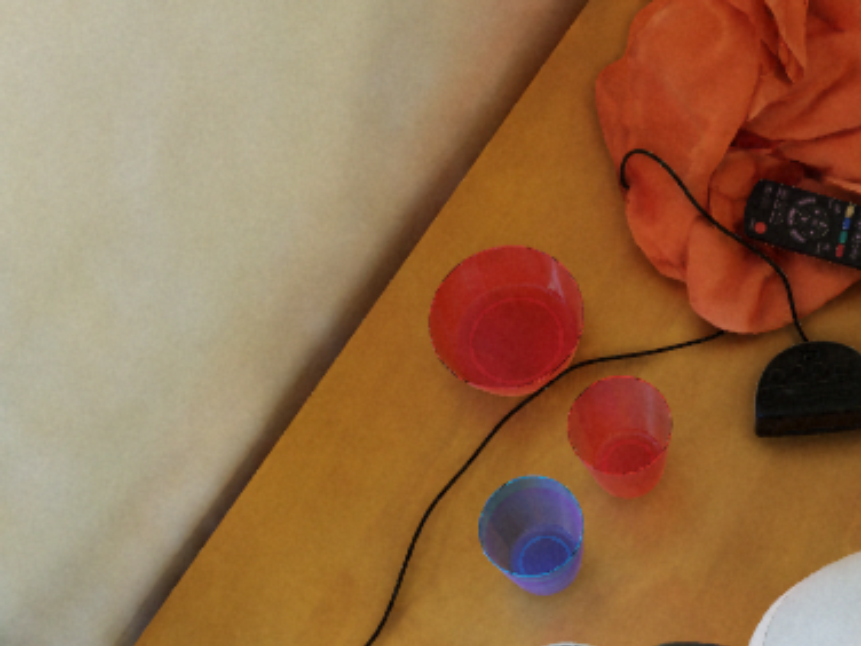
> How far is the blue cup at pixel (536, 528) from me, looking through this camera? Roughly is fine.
around 1.8m
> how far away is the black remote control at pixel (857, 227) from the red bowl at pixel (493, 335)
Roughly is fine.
around 0.3m
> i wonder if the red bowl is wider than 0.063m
yes
